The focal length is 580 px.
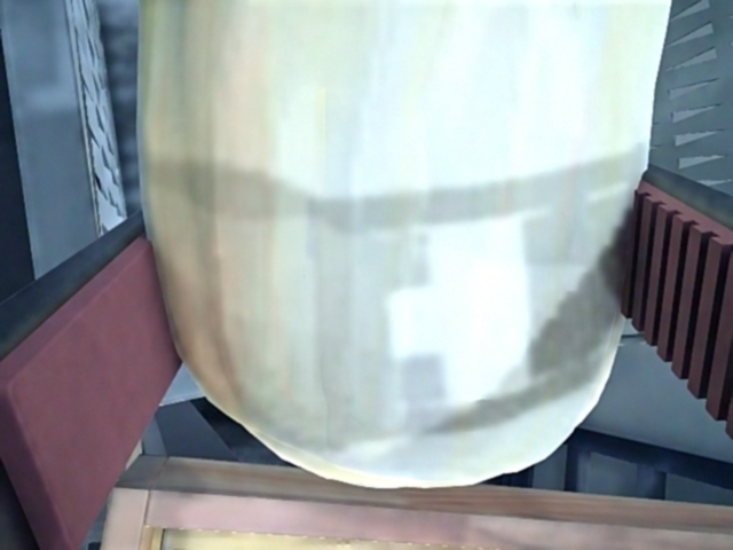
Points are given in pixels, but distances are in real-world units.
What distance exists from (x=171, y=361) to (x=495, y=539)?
222 millimetres

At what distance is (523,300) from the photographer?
72mm

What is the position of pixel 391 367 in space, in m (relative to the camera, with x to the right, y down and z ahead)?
(0.003, 0.012, 0.073)

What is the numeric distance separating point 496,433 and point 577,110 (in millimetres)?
43

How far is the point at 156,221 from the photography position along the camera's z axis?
76mm

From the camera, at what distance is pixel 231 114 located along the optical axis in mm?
66

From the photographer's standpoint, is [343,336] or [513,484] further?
[513,484]

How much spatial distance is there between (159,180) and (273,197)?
0.017 m

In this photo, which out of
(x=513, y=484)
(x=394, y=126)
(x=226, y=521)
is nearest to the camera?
(x=394, y=126)

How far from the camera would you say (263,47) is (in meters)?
0.063

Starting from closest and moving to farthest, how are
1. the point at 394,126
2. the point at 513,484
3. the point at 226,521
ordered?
the point at 394,126
the point at 226,521
the point at 513,484

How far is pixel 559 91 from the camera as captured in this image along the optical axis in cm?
6.8

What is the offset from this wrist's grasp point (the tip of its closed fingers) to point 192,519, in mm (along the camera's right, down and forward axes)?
(-74, 108, 123)

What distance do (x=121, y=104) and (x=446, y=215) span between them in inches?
12.41

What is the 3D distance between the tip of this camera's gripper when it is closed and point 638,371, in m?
0.868

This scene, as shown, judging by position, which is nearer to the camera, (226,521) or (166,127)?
(166,127)

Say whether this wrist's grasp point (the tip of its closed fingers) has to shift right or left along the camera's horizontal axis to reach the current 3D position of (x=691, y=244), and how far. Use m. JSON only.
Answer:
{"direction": "right", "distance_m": 0.032}

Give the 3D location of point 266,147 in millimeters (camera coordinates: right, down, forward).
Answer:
(-11, -15, 66)

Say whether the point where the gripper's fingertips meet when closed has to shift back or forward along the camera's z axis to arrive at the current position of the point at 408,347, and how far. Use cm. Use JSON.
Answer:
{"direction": "back", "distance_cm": 3.6}

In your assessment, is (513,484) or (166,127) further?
(513,484)

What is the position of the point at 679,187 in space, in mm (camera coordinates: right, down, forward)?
(41, -12, 76)

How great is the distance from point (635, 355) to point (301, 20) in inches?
36.30

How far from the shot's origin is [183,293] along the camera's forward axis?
0.253ft

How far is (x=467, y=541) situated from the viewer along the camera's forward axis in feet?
0.836

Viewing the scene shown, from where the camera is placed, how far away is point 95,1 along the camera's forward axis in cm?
32.0

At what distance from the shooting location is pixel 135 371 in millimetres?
70

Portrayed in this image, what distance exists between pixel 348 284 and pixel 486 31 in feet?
0.106
